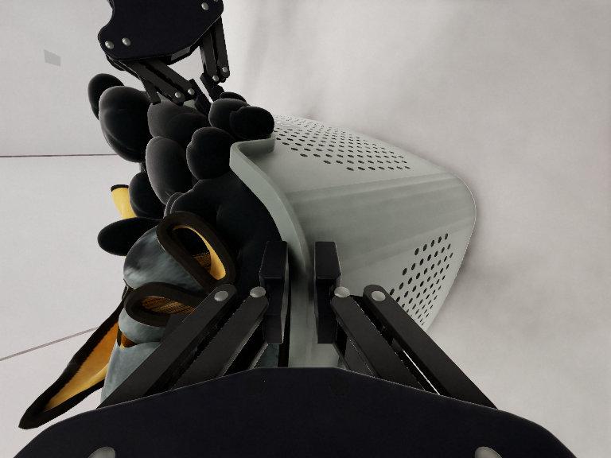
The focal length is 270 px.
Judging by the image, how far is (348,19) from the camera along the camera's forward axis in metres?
0.286

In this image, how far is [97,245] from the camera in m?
0.484

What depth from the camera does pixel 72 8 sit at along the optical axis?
1.453 ft

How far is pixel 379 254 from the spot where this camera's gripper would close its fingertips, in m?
0.050

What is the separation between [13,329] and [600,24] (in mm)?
671

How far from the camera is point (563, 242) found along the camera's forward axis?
18.4 centimetres

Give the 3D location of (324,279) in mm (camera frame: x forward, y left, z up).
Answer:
(81, -6, -15)

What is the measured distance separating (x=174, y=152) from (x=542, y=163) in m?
0.255

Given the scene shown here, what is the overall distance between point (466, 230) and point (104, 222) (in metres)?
0.601

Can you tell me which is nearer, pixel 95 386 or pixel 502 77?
pixel 95 386

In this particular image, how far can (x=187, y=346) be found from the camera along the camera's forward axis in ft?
0.205

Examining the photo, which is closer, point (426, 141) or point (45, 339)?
point (426, 141)

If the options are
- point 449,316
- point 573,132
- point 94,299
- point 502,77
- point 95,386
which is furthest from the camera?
point 94,299

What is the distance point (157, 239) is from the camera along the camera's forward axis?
133 millimetres

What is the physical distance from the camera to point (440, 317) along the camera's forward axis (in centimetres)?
26.7

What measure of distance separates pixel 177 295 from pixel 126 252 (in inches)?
2.18

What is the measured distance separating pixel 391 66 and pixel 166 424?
305 millimetres

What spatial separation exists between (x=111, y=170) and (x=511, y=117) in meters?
0.715

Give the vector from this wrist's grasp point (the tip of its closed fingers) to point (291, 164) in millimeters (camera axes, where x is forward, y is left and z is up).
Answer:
(41, 6, 46)

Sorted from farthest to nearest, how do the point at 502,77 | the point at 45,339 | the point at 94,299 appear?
the point at 94,299
the point at 45,339
the point at 502,77

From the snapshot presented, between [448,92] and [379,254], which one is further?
[448,92]

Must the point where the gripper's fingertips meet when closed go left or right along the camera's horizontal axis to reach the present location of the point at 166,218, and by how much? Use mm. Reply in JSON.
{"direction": "left", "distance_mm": 68}

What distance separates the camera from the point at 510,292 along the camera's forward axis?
215 mm

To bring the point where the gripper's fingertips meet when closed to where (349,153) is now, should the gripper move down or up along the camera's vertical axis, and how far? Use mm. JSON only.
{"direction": "up", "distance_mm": 66}

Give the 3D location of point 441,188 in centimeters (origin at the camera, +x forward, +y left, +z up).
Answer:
(19.2, -9.8, 2.9)

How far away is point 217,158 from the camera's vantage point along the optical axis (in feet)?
0.487

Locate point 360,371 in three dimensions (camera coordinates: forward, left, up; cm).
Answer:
(6.6, -1.4, -3.5)
